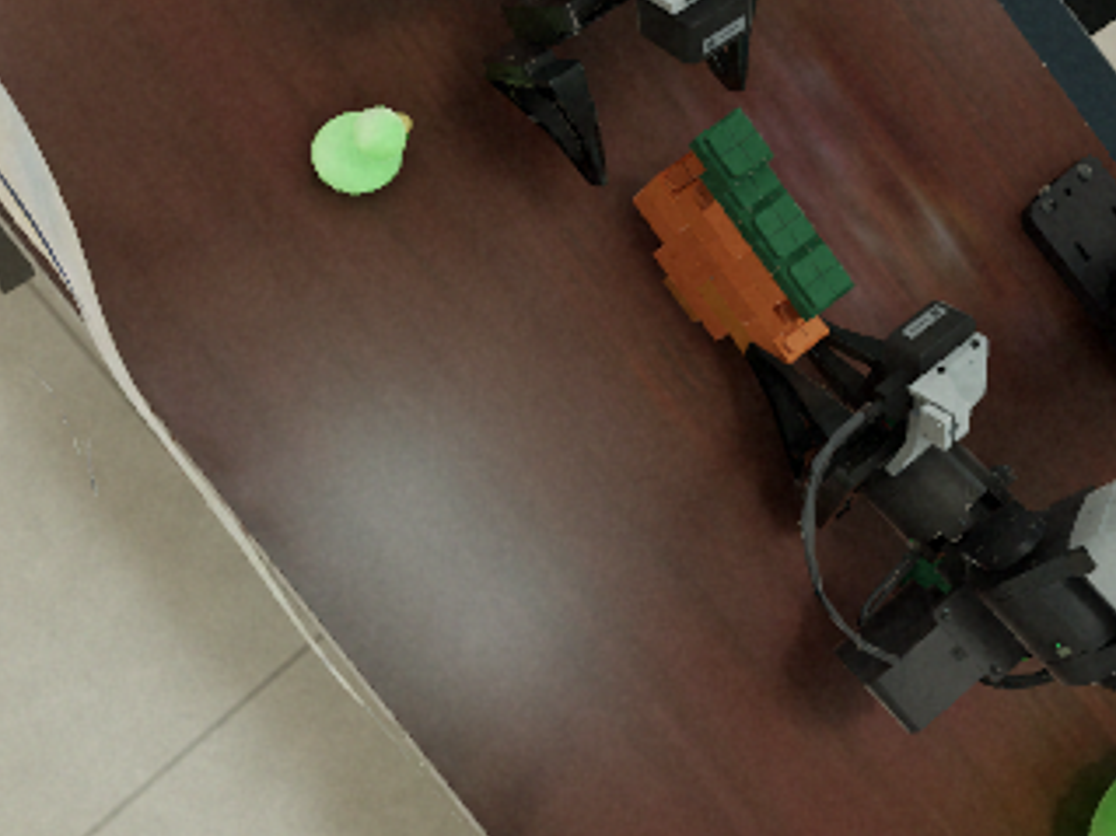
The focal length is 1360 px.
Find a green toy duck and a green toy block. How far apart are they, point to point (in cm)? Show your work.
Green toy duck: pixel (362, 141), depth: about 72.6 cm
Green toy block: pixel (736, 152), depth: about 68.5 cm
Offset across the image: about 19.4 cm
Depth offset = 72.6 - 68.5 = 4.1 cm
Straight-line distance = sqrt(offset across the image^2 + depth offset^2) = sqrt(19.4^2 + 4.1^2) = 19.8 cm
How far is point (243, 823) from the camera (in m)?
1.412
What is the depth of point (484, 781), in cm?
73.7
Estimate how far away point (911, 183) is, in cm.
85.9
